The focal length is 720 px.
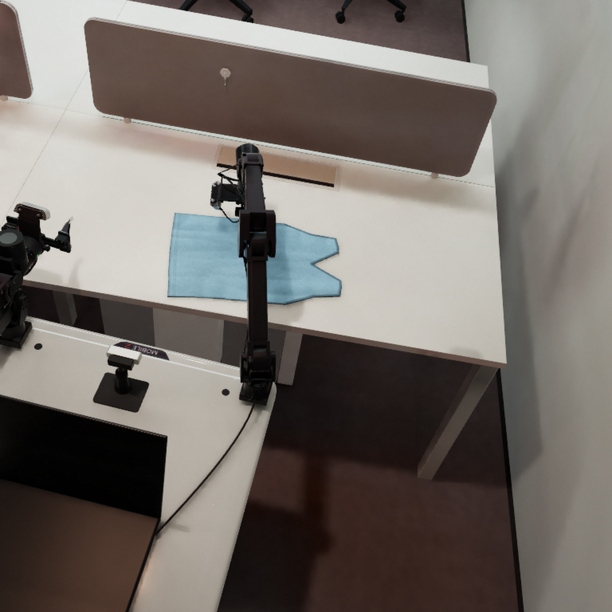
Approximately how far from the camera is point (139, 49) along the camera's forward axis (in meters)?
2.090

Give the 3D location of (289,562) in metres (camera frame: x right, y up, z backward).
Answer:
(-0.051, -0.804, -2.253)

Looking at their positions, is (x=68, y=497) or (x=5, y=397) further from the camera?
(x=68, y=497)

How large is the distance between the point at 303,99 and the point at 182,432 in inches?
42.19

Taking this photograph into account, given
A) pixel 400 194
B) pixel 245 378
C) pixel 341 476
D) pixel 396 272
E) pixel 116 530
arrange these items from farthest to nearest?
pixel 341 476 → pixel 400 194 → pixel 396 272 → pixel 245 378 → pixel 116 530

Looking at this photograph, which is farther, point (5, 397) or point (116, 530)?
point (116, 530)

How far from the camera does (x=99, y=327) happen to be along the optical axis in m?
2.713

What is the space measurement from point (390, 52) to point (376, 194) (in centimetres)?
81.3

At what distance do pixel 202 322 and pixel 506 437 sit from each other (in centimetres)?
116.1

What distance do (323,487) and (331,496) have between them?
1.57 inches

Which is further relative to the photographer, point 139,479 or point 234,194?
point 234,194

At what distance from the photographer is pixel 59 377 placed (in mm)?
1697

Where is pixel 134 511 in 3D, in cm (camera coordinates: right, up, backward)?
(-35.6, -42.8, -149.5)

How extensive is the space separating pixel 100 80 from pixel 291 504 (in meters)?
1.468

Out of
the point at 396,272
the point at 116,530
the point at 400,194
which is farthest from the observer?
the point at 400,194

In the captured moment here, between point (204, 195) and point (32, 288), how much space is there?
102.7 centimetres

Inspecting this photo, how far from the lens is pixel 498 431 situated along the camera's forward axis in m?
2.645

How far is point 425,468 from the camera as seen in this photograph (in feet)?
7.977

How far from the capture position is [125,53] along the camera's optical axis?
2.106 meters

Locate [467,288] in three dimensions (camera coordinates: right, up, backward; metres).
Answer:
(0.457, 0.051, -2.040)

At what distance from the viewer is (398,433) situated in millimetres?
2587

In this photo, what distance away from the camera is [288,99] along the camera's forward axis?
7.077 ft

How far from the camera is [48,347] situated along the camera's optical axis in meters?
1.746
